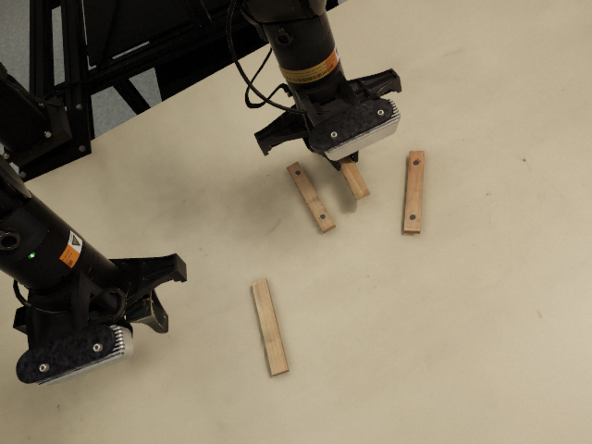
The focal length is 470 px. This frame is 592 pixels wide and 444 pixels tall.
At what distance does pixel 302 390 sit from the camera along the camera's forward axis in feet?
1.589

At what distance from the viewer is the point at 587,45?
591mm

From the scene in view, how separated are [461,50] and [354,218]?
0.286m

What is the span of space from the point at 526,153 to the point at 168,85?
841 millimetres

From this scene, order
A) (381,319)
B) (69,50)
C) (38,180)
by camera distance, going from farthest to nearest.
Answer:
(69,50) > (38,180) > (381,319)

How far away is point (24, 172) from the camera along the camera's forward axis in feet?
2.414

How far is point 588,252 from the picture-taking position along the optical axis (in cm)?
47.5

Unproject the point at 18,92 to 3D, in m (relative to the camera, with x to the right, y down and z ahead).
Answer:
(-0.397, -0.185, 0.679)

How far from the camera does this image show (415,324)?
0.486m

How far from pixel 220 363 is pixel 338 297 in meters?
0.148

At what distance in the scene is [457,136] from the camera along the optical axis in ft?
1.897

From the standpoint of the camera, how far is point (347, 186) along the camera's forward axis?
1.921ft

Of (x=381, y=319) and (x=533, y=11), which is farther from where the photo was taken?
(x=533, y=11)

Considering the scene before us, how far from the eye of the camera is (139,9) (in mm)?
926

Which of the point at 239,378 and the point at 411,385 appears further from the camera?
the point at 239,378

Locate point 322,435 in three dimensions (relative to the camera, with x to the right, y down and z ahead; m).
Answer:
(0.026, 0.207, 0.460)

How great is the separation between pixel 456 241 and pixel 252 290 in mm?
235

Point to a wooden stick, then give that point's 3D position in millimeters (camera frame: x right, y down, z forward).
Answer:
(413,208), at (133, -15, 540)
